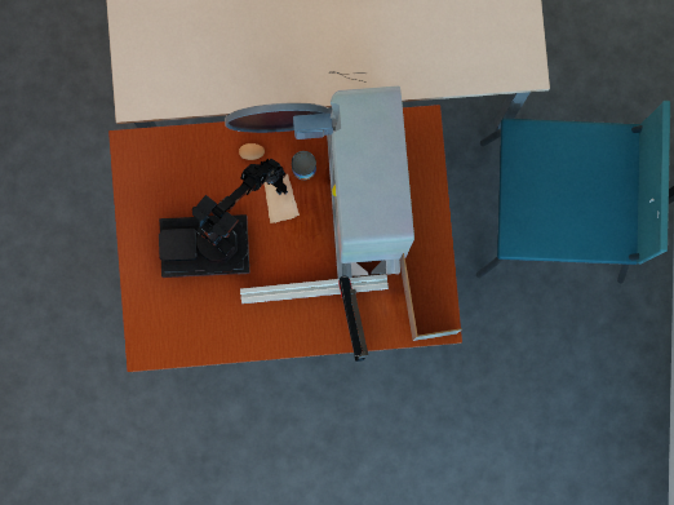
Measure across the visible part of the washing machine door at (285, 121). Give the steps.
True span ~ 27.7 cm
Opposite edges: (224, 121), (332, 121)
Apparent span = 332 - 224 = 108 px
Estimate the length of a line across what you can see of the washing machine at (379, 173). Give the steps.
True span ~ 18.3 cm
Opposite edges: (333, 177), (407, 171)
Apparent span = sqrt((407 - 333)**2 + (177 - 171)**2) = 74 px
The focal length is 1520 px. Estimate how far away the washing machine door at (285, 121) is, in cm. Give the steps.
Distance = focal length * true span / apparent span = 1520 * 27.7 / 108 = 389.9 cm
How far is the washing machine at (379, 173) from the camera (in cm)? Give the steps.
Distance = focal length * true span / apparent span = 1520 * 18.3 / 74 = 375.9 cm
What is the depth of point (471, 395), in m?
4.887
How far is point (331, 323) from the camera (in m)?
4.137
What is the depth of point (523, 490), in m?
4.874
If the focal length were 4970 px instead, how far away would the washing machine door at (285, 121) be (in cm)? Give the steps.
Distance = focal length * true span / apparent span = 4970 * 27.7 / 108 = 1274.7 cm
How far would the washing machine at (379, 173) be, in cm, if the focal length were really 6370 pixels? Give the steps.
Distance = focal length * true span / apparent span = 6370 * 18.3 / 74 = 1575.3 cm
